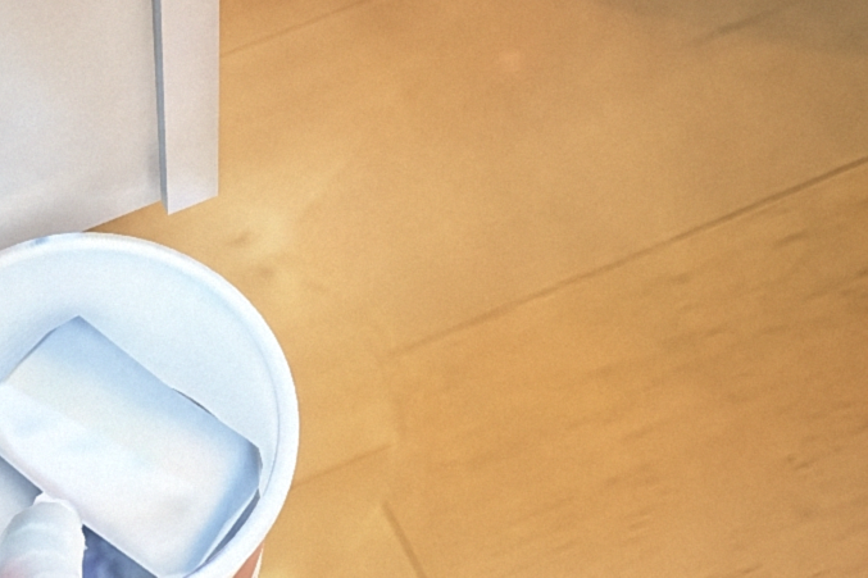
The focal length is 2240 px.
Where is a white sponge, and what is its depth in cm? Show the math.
Location: (78, 445)
Edges: (12, 368), (230, 529)
Apparent size = √((230 − 12)² + (529 − 368)²) = 271 px
Real size ≈ 9.0 cm
Depth = focal length × real size / apparent size = 2240 × 9.0 / 271 = 74.4 cm
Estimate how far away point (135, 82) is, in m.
0.687
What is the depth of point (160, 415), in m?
0.714
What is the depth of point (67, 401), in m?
0.724
